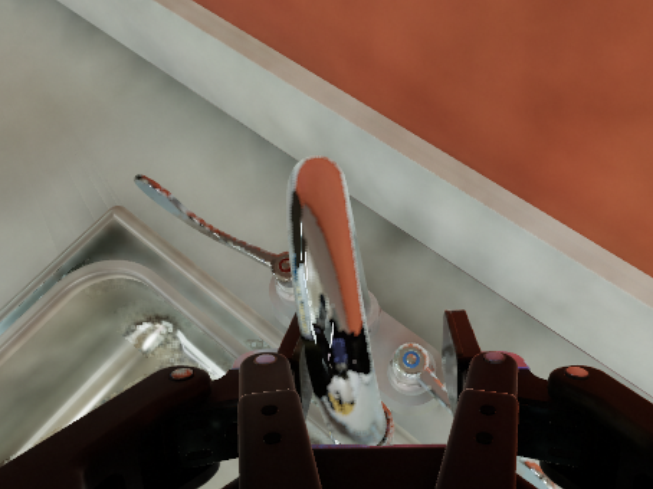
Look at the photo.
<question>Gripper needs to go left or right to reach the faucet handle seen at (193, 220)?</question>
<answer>Going by the photo, left.</answer>
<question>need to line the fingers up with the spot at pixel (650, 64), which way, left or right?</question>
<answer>Confirmed: right.</answer>
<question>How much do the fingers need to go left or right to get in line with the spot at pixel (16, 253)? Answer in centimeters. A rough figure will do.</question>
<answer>30 centimeters to the left, approximately.</answer>
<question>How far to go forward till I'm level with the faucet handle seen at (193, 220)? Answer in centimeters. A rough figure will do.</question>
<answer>Roughly 17 centimeters ahead of the tips.</answer>
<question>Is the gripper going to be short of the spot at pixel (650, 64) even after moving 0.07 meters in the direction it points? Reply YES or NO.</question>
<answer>NO.</answer>
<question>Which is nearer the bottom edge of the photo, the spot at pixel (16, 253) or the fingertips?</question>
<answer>The fingertips are closer to the bottom edge than the spot at pixel (16, 253).</answer>
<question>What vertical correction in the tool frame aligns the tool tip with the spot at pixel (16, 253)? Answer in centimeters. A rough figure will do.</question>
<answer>You'd move 4 centimeters down.</answer>
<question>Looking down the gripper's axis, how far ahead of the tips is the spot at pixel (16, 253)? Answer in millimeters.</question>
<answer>244 millimeters forward.</answer>
